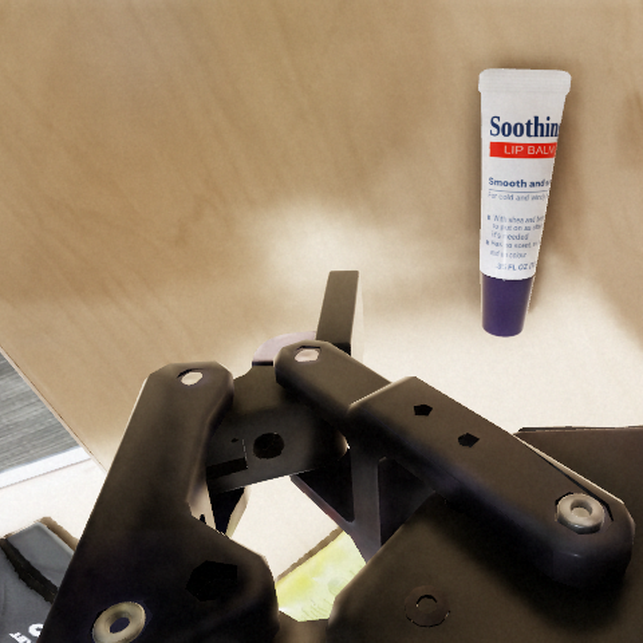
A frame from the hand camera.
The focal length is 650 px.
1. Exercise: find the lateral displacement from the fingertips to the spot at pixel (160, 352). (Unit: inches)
Left by 5 in.
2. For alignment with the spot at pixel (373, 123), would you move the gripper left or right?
Left.
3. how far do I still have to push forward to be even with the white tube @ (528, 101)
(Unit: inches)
2 in.
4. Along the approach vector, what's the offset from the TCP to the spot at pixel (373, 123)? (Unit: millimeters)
54 mm.
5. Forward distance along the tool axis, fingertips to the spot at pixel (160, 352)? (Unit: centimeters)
5 cm.
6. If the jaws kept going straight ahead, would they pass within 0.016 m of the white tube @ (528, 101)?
No.
